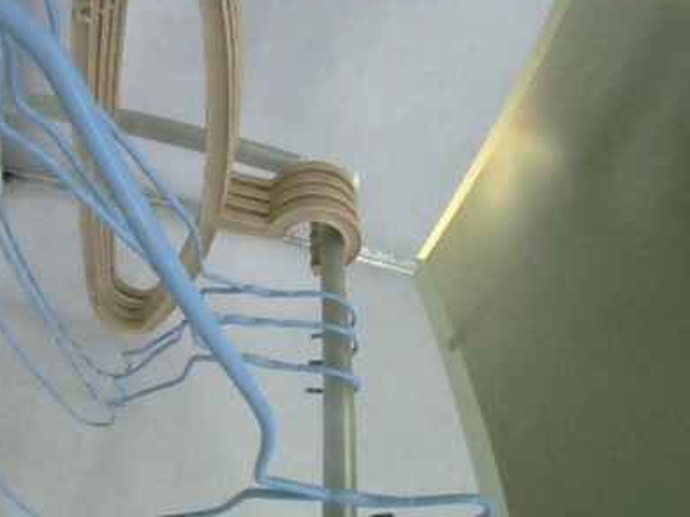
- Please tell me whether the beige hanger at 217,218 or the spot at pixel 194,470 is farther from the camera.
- the spot at pixel 194,470
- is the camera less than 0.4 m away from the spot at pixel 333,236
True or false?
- true
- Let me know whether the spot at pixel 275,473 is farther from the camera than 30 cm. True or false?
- true
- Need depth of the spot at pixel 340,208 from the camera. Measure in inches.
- roughly 11.3 in
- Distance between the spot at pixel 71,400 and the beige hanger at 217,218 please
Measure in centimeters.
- roughly 33.9 cm
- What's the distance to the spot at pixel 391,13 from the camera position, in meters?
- roughly 0.615 m
